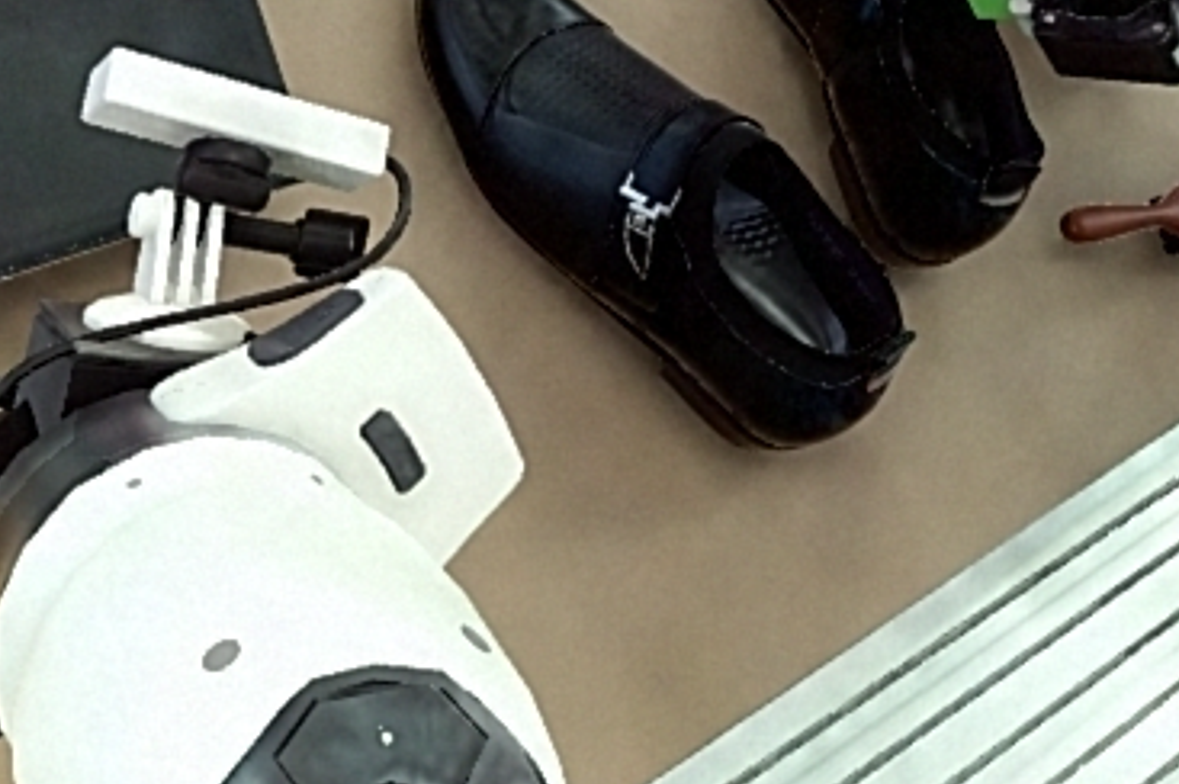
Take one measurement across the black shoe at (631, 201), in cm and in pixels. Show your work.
True span ≈ 10.3 cm
Edges: (561, 272), (727, 106)
Span in pixels = √((727 − 561)² + (272 − 106)²) = 235 px
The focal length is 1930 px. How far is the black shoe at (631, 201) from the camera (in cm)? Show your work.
Depth = focal length × true span / span in pixels = 1930 × 10.3 / 235 = 84.6 cm
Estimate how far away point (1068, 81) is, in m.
1.025
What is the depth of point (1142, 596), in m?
1.077
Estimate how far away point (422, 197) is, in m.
0.837
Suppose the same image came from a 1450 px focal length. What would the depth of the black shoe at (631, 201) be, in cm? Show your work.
Depth = focal length × true span / span in pixels = 1450 × 10.3 / 235 = 63.6 cm
